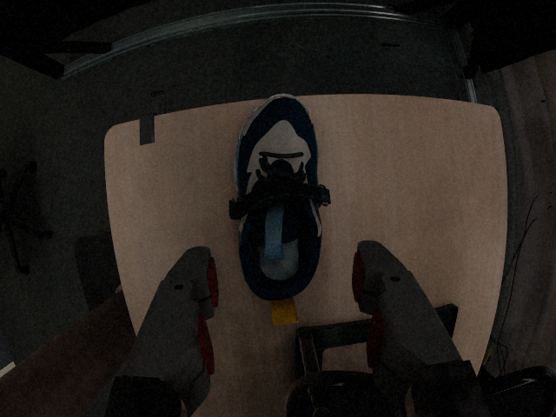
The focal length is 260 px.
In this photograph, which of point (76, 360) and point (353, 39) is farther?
point (353, 39)

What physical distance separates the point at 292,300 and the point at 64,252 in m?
1.292

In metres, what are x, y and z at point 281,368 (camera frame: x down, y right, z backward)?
(0.227, 0.004, -0.315)

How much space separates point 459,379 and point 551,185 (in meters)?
1.852

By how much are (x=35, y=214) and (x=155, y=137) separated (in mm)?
1297

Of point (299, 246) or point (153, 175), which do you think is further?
point (153, 175)

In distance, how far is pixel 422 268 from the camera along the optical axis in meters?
0.305

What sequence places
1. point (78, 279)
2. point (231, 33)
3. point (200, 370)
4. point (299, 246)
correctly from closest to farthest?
point (200, 370), point (299, 246), point (231, 33), point (78, 279)

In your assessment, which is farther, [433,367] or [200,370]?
[200,370]

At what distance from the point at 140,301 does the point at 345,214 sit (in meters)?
0.297

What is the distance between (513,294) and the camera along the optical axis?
0.980 m

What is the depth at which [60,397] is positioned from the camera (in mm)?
237

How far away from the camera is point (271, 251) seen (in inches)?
9.10

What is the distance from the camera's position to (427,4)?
2.302ft

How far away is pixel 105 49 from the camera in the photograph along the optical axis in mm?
777

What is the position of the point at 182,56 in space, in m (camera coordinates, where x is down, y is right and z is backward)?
(-0.626, -0.390, -0.875)

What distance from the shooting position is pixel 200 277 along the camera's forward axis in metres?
0.146

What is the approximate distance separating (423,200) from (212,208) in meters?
0.267

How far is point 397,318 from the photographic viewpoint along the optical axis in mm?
100

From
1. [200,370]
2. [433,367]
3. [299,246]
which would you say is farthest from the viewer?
[299,246]

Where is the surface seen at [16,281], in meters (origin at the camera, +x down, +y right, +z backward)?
(0.457, -1.625, -0.953)

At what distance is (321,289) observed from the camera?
0.305 meters

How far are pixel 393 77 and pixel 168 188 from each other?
0.994m
